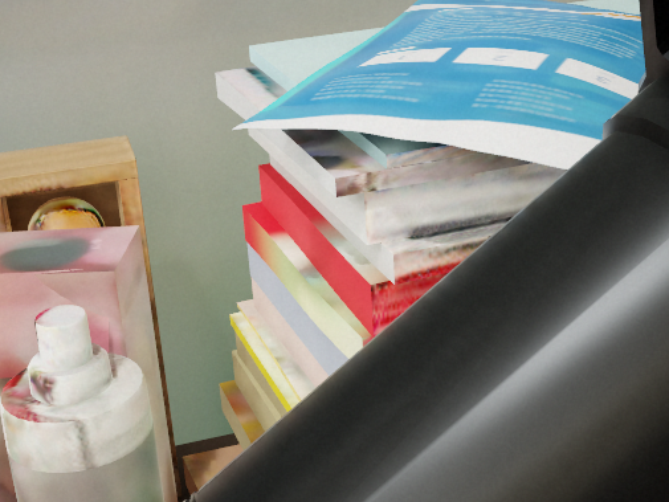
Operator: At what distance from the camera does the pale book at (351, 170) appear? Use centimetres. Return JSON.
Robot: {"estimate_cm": 39.5}
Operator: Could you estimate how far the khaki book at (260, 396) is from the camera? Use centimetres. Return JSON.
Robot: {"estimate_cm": 54.2}
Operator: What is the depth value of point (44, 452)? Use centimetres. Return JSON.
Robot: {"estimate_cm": 46.1}
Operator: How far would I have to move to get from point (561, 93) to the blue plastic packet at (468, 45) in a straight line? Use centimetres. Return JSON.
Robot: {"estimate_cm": 6.1}
